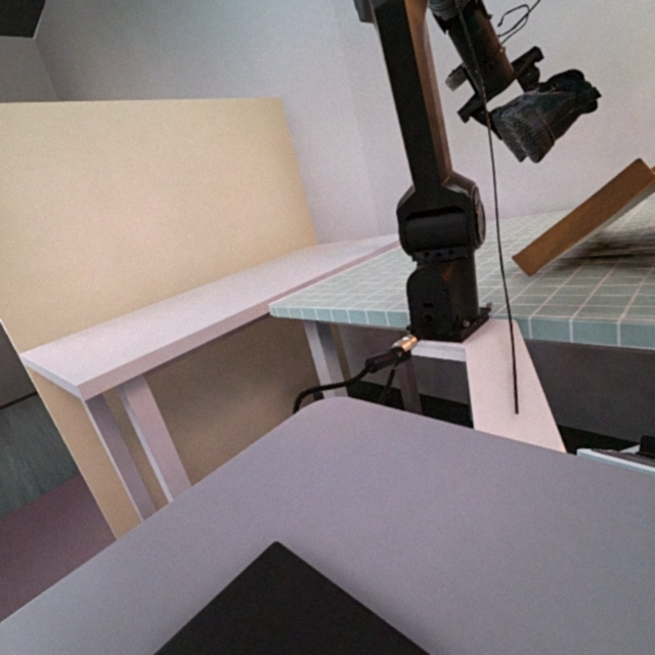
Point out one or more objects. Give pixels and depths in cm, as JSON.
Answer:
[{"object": "brown cardboard shoe box", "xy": [548, 249], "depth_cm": 60.3}, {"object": "black shoe", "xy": [541, 118], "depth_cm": 55.4}]

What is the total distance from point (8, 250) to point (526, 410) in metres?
1.333

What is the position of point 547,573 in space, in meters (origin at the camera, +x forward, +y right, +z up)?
(0.144, 0.079, -0.089)

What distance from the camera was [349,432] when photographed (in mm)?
258

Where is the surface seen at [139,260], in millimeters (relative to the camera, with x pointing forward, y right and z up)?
(1362, -642, 229)

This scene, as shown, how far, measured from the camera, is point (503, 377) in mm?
447

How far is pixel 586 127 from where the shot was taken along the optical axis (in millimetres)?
1042

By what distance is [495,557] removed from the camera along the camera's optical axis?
15.4 cm

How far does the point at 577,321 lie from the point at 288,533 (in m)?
0.431

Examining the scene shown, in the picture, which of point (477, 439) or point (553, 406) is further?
point (553, 406)

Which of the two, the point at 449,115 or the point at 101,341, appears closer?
the point at 101,341

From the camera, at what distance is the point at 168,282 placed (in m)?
1.436

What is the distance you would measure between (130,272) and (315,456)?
4.292 ft

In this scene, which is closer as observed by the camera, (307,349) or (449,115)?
(449,115)

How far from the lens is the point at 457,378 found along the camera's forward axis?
1.664 meters

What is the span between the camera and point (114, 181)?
1.294m

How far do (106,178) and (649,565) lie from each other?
4.959ft

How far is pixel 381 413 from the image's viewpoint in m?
0.269
